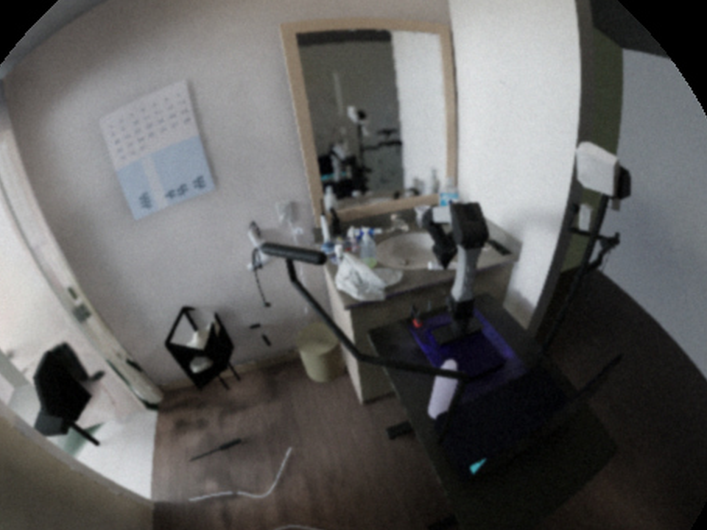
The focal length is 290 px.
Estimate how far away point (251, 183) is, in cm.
123.0
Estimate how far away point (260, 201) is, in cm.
130.1
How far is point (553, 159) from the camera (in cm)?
78.7
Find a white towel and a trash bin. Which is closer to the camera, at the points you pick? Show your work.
White towel: at (354, 270), depth ≈ 109.9 cm
Trash bin: at (323, 348), depth ≈ 167.2 cm
Depths: 109.9 < 167.2
Closer to the camera: white towel
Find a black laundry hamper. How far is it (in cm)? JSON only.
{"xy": [214, 349], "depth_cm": 152.2}
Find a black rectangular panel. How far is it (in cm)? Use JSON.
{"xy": [517, 423], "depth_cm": 66.1}
